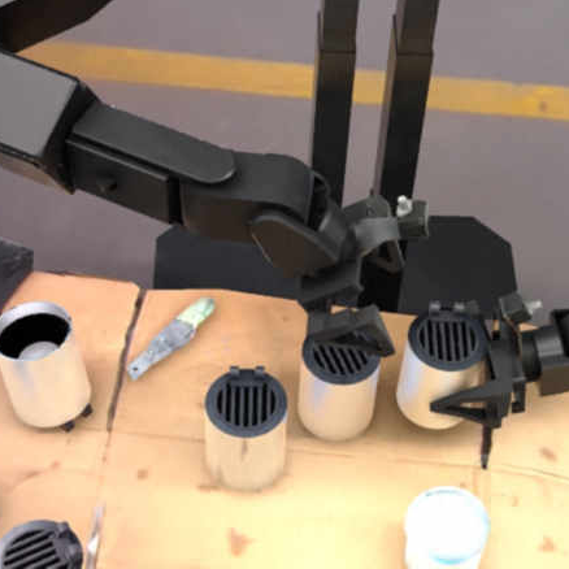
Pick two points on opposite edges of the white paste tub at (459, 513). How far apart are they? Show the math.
Physical span ≈ 8.5 cm
Endpoints: (405, 527), (489, 527)
Span in pixels = 489 − 405 = 84 px
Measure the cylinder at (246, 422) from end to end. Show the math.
Physical span ≈ 13.5 cm
Endpoints: (246, 368), (246, 492)
Span in pixels = 492 − 368 = 124 px
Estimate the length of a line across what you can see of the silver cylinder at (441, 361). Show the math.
Physical span ≈ 14.4 cm
Endpoints: (425, 427), (456, 302)
Span in pixels = √((456 − 425)² + (427 − 302)²) = 129 px
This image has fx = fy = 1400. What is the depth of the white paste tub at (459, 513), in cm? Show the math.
Distance from the camera = focal length × physical span ÷ span in pixels = 1400 × 8.5 ÷ 84 = 141.7 cm
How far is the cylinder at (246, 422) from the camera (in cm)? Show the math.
Distance from the camera = focal length × physical span ÷ span in pixels = 1400 × 13.5 ÷ 124 = 152.4 cm
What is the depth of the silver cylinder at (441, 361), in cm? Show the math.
Distance from the camera = focal length × physical span ÷ span in pixels = 1400 × 14.4 ÷ 129 = 156.3 cm
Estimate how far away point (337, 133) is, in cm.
179.8
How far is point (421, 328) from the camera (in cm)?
147.3
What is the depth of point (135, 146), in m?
1.210
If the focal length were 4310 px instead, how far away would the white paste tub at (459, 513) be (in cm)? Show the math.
Distance from the camera = focal length × physical span ÷ span in pixels = 4310 × 8.5 ÷ 84 = 436.1 cm
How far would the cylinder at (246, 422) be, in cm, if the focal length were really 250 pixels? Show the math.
Distance from the camera = focal length × physical span ÷ span in pixels = 250 × 13.5 ÷ 124 = 27.2 cm
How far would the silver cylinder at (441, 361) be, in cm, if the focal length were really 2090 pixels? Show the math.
Distance from the camera = focal length × physical span ÷ span in pixels = 2090 × 14.4 ÷ 129 = 233.3 cm
